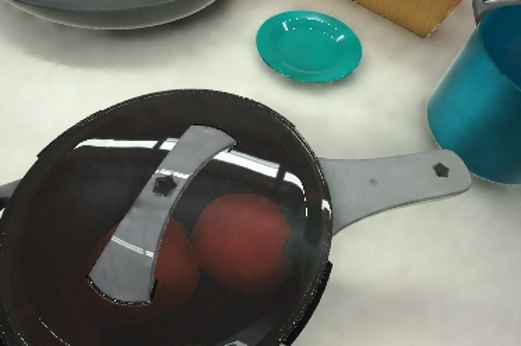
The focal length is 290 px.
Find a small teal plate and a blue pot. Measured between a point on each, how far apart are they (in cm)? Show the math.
Small teal plate: at (312, 49), depth ~ 27.4 cm
Blue pot: at (488, 95), depth ~ 17.4 cm
Gap across the image ~ 12.0 cm
Depth gap = 27.4 - 17.4 = 10.0 cm
Distance = sqrt(gap across the image**2 + depth gap**2) = sqrt(12.0**2 + 10.0**2) = 15.6 cm
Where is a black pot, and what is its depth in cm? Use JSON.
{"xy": [365, 186], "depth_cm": 12.4}
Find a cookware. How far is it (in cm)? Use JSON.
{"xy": [92, 307], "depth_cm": 8.0}
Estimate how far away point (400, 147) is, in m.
0.230
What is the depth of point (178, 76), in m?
0.243
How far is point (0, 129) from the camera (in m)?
0.201
